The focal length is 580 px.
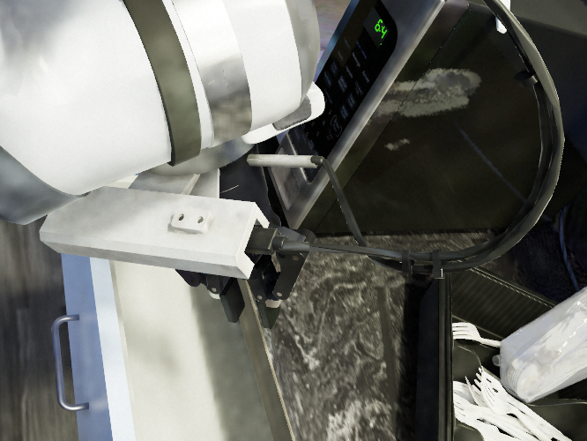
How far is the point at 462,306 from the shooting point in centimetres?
71.6

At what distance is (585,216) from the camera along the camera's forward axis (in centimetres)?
90.6

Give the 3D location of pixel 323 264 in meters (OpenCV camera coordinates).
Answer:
(0.036, 0.052, 0.700)

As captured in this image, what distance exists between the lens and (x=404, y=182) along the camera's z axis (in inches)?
26.36

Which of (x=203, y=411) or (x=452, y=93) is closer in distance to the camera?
(x=452, y=93)

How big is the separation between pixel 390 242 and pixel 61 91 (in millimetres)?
599

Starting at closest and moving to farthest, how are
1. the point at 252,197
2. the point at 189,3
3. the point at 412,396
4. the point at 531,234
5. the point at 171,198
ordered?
1. the point at 189,3
2. the point at 171,198
3. the point at 252,197
4. the point at 412,396
5. the point at 531,234

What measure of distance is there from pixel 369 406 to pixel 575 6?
19.08 inches

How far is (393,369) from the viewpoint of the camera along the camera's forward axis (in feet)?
2.11

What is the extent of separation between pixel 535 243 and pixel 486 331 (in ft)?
0.80

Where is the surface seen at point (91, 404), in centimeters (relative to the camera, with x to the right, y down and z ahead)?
(-20.3, 18.5, 61.6)

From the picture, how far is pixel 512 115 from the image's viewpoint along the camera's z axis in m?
0.62

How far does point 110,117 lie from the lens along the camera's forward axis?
22.8cm

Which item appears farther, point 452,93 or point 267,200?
point 452,93

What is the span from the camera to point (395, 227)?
75.3cm

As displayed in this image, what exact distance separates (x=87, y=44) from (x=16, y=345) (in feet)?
4.33

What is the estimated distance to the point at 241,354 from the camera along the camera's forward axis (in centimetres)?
77.9

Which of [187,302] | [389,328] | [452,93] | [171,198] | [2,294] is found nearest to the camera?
[171,198]

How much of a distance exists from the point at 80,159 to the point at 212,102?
0.185 ft

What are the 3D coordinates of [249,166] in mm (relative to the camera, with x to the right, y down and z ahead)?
(-29, -37, 396)

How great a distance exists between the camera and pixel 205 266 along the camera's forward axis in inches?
12.83

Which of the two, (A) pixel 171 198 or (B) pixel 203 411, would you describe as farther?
(B) pixel 203 411

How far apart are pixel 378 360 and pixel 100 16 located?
1.674 feet
